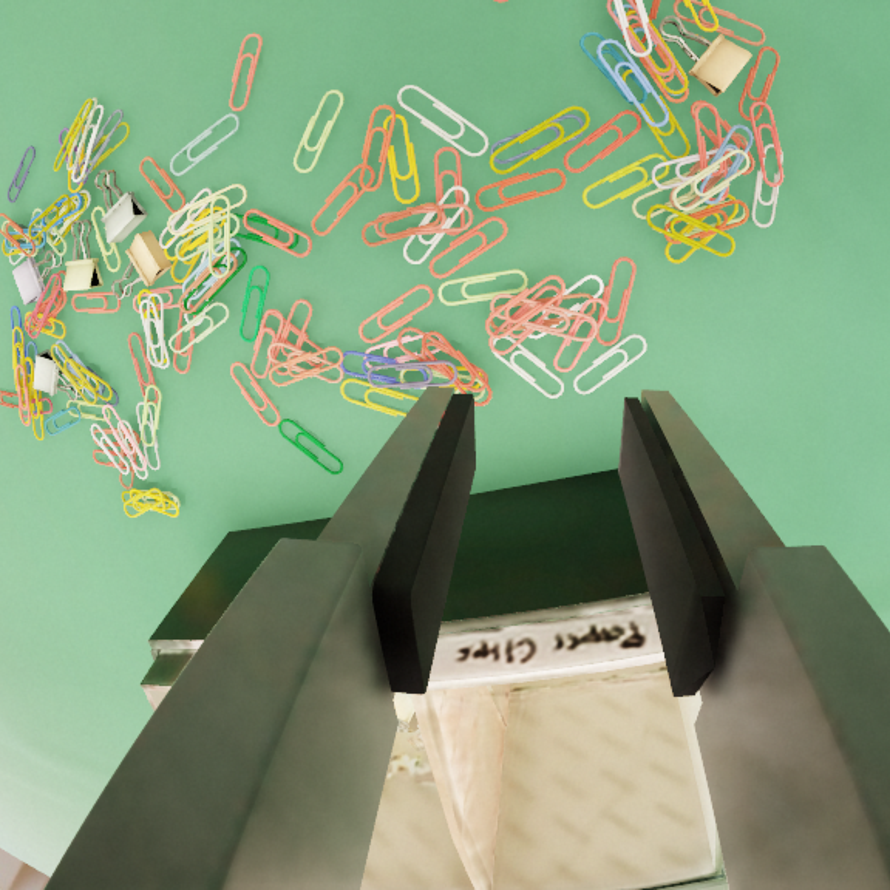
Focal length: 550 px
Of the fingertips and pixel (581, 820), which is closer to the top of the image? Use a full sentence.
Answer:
The fingertips are closer to the top edge than pixel (581, 820).
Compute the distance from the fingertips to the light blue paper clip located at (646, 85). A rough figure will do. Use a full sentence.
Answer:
From the fingertips, the distance to the light blue paper clip located at (646, 85) comes to 0.12 metres.
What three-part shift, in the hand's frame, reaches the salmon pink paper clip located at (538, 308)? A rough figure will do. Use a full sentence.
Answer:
Getting the fingertips onto the salmon pink paper clip located at (538, 308) requires moving 0.00 metres to the left, 0.00 metres up and 0.09 metres forward.
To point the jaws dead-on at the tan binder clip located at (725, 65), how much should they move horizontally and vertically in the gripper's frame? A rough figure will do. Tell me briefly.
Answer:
You'd move 0.05 metres to the right and 0.08 metres up.
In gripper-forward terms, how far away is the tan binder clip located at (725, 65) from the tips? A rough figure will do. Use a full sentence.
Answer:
Depth-wise, along the approach, the tan binder clip located at (725, 65) lies in front of the fingers by 0.09 metres.
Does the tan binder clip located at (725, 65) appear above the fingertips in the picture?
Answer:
Yes.
